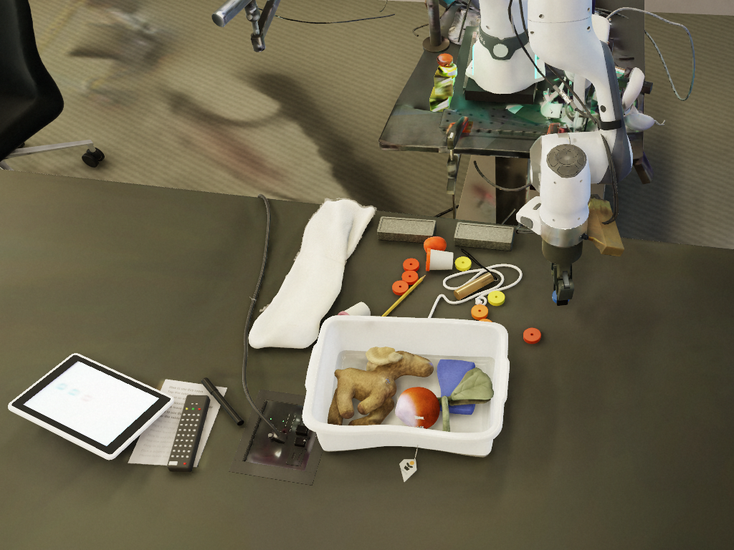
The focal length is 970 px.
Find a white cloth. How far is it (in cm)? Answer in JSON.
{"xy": [292, 321], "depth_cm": 198.7}
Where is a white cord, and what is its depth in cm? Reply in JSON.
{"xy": [482, 293], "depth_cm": 203.4}
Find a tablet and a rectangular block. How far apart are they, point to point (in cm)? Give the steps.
Tablet: at (102, 393), depth ≈ 190.5 cm
Rectangular block: at (496, 236), depth ≈ 211.0 cm
Difference in the image plane ≈ 85.8 cm
Depth difference = 211.0 - 190.5 = 20.5 cm
Total distance = √(difference in the image plane² + depth difference²) = √(85.8² + 20.5²) = 88.2 cm
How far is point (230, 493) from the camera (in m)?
1.785
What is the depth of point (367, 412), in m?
1.826
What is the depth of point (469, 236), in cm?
211.8
